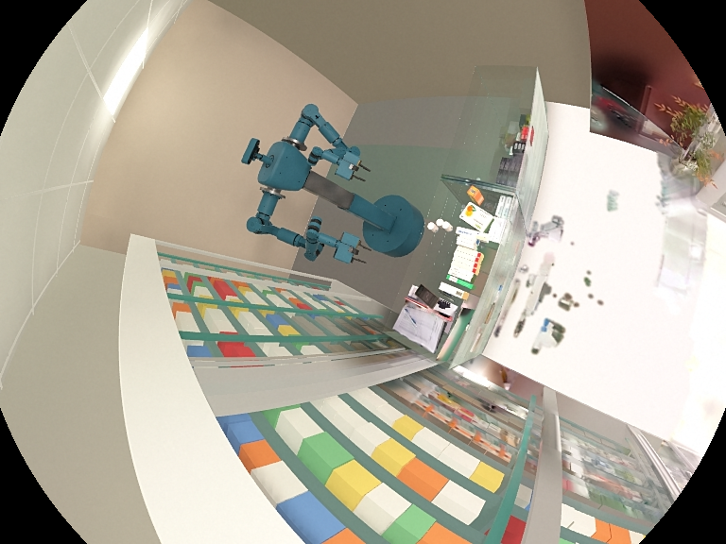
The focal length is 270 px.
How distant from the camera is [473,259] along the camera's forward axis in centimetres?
125.7

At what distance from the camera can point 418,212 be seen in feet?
7.739

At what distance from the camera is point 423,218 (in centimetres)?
241.9

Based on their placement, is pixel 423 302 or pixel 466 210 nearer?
pixel 466 210

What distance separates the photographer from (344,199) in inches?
74.19

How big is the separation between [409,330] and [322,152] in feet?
3.571

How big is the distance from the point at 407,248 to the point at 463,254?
1.102 meters

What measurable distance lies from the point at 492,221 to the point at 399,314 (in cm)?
73.9

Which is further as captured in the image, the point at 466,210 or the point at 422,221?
the point at 422,221

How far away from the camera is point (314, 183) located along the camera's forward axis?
1.653 metres

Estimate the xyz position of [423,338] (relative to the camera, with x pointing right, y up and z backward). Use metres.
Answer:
(0.332, -0.363, -1.399)

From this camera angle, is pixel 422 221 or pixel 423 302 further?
pixel 422 221

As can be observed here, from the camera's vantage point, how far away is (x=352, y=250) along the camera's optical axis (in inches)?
51.61

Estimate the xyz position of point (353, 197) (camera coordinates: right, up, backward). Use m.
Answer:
(-0.074, 0.552, -1.934)

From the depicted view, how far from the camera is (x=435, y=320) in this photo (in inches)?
53.83

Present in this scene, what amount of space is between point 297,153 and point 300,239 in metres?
0.523

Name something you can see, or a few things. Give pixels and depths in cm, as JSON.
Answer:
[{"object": "green pharmacist sign", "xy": [455, 334], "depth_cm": 125.4}]

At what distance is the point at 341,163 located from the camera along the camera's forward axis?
1.336m
